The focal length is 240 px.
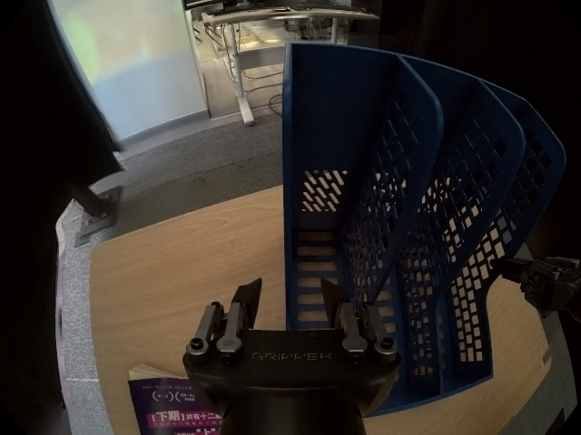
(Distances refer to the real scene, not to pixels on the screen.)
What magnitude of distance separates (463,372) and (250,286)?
1.055 ft

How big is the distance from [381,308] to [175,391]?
1.009 feet

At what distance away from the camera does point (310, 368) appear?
7.9 centimetres

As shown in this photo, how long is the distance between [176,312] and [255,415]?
30.6 cm

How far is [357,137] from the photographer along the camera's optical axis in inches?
8.18

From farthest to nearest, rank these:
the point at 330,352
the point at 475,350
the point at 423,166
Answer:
1. the point at 475,350
2. the point at 423,166
3. the point at 330,352

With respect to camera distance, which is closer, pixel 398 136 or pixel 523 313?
pixel 398 136

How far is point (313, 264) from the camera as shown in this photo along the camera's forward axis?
34.0 centimetres

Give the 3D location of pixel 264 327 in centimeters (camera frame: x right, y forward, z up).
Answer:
(-3.5, 29.2, -14.8)

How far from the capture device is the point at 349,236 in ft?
1.007

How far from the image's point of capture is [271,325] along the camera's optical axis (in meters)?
0.293

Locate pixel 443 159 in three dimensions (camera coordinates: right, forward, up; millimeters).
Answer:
(160, 207, 61)

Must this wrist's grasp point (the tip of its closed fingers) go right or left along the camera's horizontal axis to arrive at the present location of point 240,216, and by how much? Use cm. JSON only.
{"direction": "left", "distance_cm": 8.3}

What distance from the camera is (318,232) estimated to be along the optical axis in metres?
0.363

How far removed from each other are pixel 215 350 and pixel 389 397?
25.7 cm

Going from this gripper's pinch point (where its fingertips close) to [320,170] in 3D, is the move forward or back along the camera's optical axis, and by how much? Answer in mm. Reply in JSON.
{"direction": "forward", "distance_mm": 52}

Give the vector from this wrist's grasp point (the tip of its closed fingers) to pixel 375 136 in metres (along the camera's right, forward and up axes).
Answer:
(0.077, 0.000, 0.127)

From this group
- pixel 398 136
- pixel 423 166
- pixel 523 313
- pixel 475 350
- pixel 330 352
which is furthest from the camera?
pixel 523 313

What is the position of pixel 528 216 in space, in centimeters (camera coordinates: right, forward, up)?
(24.2, 15.2, 0.1)

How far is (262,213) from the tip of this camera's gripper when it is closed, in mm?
202

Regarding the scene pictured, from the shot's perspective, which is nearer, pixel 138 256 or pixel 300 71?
pixel 300 71

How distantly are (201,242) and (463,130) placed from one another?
0.377m

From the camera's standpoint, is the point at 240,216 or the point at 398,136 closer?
the point at 398,136

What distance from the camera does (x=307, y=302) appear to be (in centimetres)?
31.0

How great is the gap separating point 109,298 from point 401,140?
1.553 ft

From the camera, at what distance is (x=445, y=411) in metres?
0.208

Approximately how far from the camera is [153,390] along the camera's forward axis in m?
0.213
